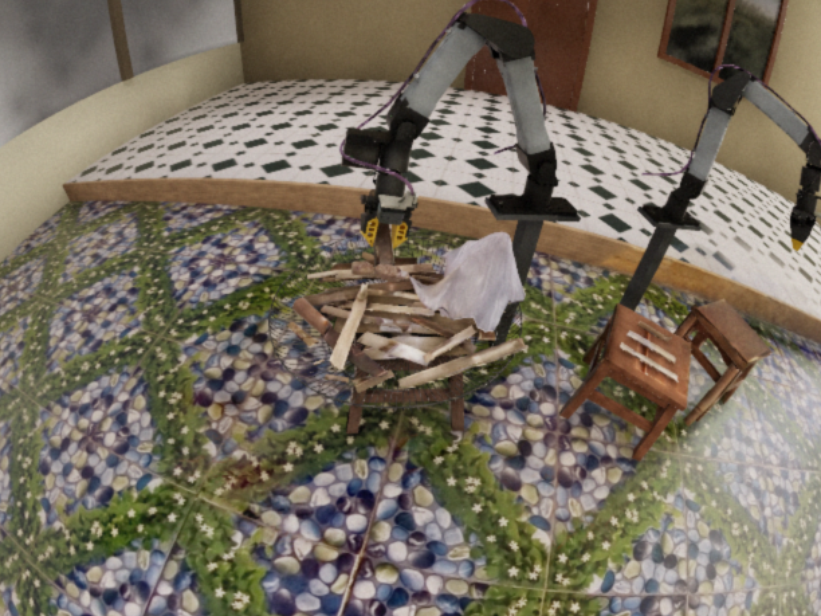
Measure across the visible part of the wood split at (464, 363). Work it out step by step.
Actual span ≈ 23.6 cm
Endpoints: (399, 386), (523, 343)
Span in pixels = √((523 - 399)² + (386 - 343)²) = 131 px
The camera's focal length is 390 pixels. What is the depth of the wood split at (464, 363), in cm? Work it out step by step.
Distance from the camera = focal length · actual span / span in pixels = 390 · 23.6 / 131 = 70.3 cm
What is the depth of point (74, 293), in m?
1.271
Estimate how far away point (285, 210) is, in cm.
163.4
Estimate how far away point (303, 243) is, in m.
1.454
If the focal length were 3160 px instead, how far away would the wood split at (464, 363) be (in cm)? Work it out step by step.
Distance from the camera = focal length · actual span / span in pixels = 3160 · 23.6 / 131 = 569.3 cm
